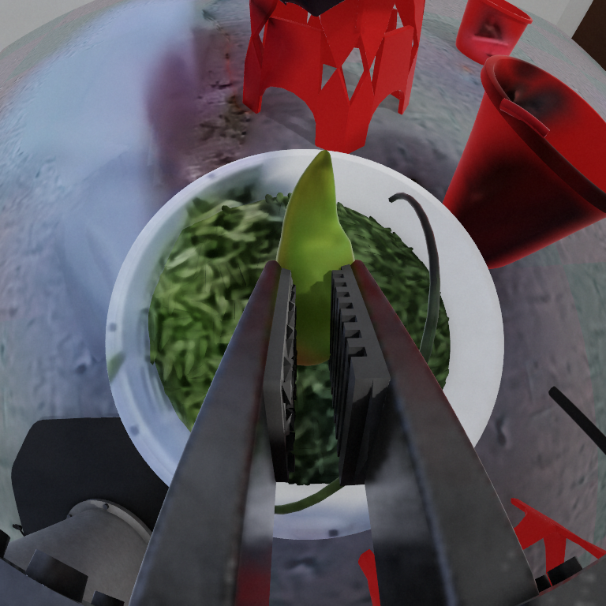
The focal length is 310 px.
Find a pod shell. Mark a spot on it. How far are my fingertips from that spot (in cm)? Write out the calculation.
Where the fingertips would meet: at (314, 308), depth ≈ 7.3 cm
Pod shell: at (311, 222), depth ≈ 5.9 cm
Ahead = object depth - fingertip depth = 5.9 - 7.3 = -1.4 cm
Right of the fingertips ≈ -0.1 cm
Down from the fingertips ≈ -1.7 cm
Distance = √(ahead² + right² + down²) = √((-1.4)² + (-0.1)² + (-1.7)²) = 2.2 cm
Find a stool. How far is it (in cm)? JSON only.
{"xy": [337, 117], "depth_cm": 56.1}
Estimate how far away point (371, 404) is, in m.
0.034
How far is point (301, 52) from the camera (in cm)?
46.8
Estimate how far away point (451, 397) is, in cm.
29.8
